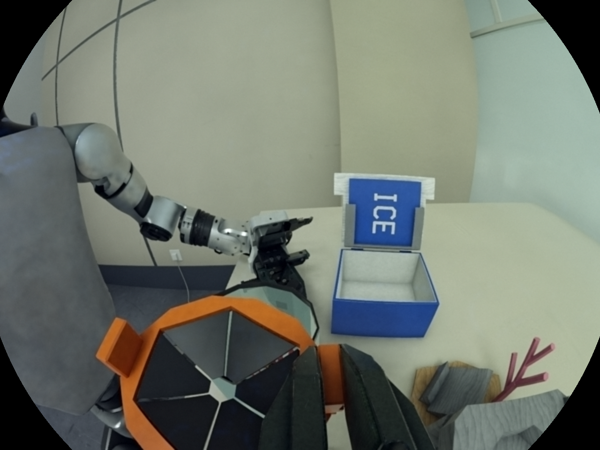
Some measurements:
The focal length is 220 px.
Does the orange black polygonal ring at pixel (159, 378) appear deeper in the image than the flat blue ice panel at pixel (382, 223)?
Nope

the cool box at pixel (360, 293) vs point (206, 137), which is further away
Point (206, 137)

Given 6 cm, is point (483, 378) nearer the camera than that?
Nope

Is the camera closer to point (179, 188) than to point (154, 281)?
Yep

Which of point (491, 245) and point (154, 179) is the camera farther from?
Point (154, 179)

